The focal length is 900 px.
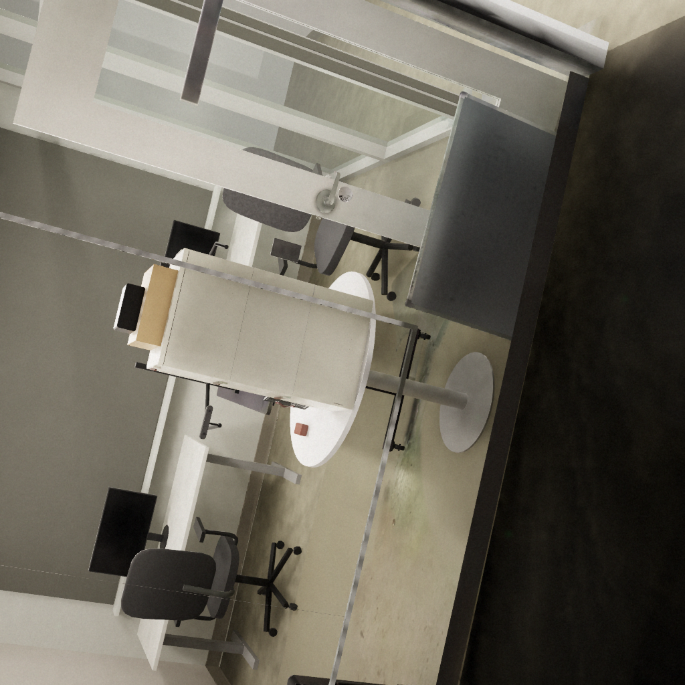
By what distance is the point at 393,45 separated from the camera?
3.87m

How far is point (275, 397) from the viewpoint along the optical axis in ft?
12.43

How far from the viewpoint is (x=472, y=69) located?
157.49 inches

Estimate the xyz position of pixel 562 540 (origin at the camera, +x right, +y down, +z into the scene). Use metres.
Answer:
(0.842, 0.755, 3.440)

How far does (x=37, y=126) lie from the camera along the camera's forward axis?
11.375 feet

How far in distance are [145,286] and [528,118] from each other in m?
1.90

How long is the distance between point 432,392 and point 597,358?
96.8cm

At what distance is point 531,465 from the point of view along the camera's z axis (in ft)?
12.30

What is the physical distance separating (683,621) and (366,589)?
93.23 inches

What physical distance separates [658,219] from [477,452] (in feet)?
4.54

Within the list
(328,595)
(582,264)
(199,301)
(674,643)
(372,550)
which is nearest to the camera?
(674,643)

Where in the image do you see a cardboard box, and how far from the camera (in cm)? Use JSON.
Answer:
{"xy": [154, 278], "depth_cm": 349.7}

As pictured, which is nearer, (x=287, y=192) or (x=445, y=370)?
(x=287, y=192)

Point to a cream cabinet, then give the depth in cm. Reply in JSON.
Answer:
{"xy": [320, 386], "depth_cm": 366.2}

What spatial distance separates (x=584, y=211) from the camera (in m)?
3.82

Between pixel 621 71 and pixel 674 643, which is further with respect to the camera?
pixel 621 71

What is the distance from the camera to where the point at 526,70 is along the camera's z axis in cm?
408.4

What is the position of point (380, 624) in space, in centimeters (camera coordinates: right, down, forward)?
(19.9, 146.1, 466.8)

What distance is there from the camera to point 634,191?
3538 mm
